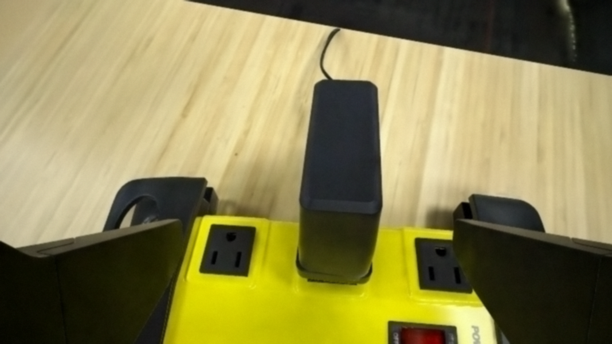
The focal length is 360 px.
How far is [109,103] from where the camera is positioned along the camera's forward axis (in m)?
0.29

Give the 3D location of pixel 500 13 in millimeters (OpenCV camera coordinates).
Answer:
(782, -638, 1440)

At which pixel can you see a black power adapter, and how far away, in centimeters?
(348,224), 13.1 centimeters

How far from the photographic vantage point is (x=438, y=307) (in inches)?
6.94

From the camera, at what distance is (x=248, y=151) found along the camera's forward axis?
0.873ft

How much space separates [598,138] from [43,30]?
18.46 inches

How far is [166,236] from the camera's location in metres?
0.10

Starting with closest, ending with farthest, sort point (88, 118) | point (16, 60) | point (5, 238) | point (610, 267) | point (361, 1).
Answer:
point (610, 267) < point (5, 238) < point (88, 118) < point (16, 60) < point (361, 1)

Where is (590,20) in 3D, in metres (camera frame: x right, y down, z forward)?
(1.116, -0.596, 1.403)

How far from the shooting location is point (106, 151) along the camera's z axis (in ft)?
0.89

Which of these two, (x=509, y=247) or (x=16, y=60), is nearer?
(x=509, y=247)

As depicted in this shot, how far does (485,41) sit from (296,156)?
1413mm

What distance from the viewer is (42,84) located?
30.0 cm

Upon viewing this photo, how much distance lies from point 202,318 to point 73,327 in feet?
0.39

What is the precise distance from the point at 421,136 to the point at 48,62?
0.32 meters

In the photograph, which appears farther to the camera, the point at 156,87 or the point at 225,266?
the point at 156,87

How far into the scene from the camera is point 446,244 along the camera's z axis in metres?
0.19

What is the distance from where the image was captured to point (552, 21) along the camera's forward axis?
1.41 m
